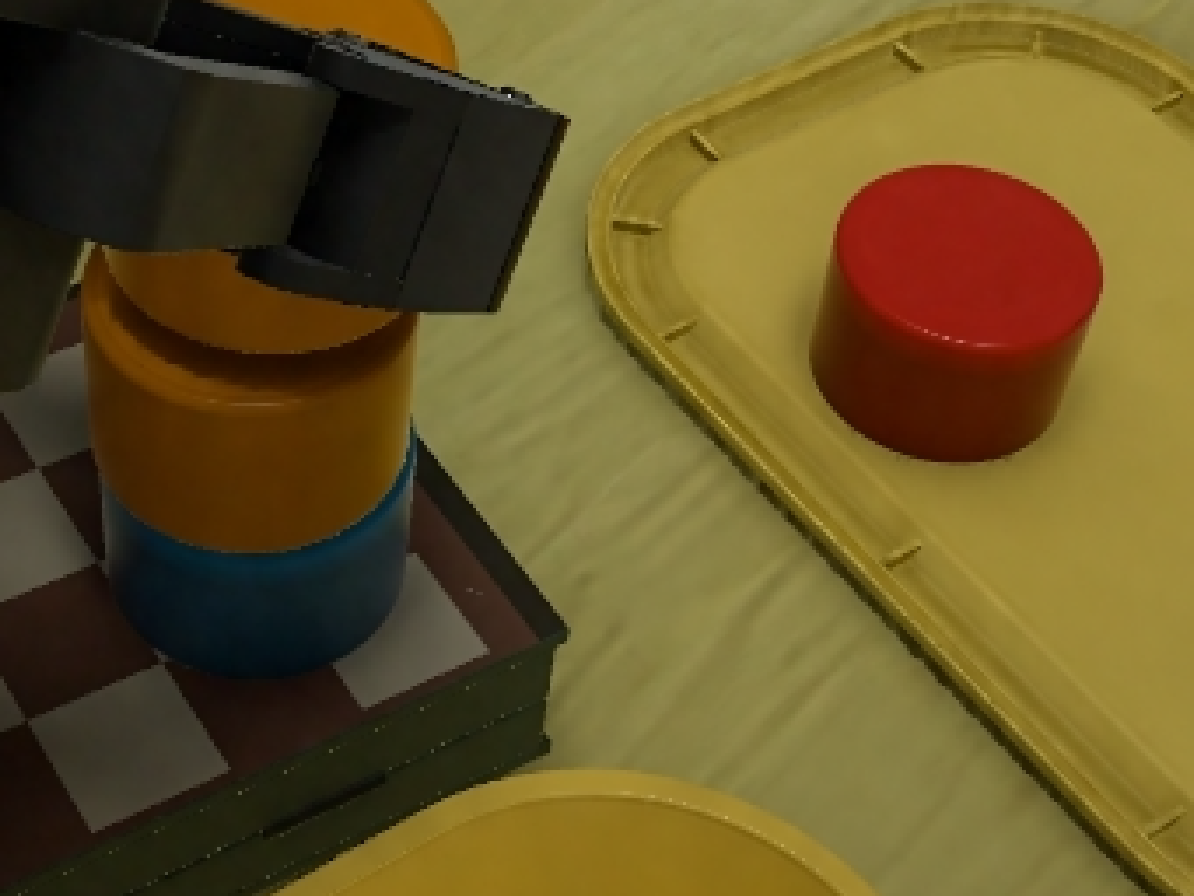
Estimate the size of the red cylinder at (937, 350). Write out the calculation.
Real span ≈ 6.3 cm
Edges: (903, 454), (998, 171)
Span in the image = √((998 - 903)² + (454 - 171)²) = 299 px
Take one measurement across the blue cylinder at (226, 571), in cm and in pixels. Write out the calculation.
Real span ≈ 5.4 cm
Edges: (112, 598), (409, 530)
Span in the image = √((409 - 112)² + (598 - 530)²) = 305 px
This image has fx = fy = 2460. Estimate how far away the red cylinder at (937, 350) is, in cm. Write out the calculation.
Depth = focal length · real span / span in the image = 2460 · 6.3 / 299 = 51.8 cm
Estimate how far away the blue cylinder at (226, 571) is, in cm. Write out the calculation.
Depth = focal length · real span / span in the image = 2460 · 5.4 / 305 = 43.6 cm
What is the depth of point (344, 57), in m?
0.261
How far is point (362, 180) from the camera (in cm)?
27.1
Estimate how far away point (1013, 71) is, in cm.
59.7
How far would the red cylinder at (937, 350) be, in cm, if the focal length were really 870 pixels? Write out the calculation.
Depth = focal length · real span / span in the image = 870 · 6.3 / 299 = 18.3 cm
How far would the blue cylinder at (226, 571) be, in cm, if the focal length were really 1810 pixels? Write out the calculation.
Depth = focal length · real span / span in the image = 1810 · 5.4 / 305 = 32.0 cm
